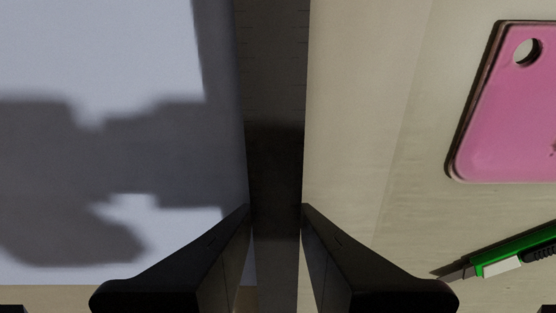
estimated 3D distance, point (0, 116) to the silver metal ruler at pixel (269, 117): 13.3 centimeters.
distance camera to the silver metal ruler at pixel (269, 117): 11.4 centimeters.
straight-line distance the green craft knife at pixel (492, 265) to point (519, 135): 9.9 centimeters.
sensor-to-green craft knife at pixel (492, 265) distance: 18.9 centimeters.
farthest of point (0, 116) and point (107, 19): Point (0, 116).
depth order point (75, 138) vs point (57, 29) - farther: Point (75, 138).
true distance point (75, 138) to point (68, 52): 4.4 centimeters.
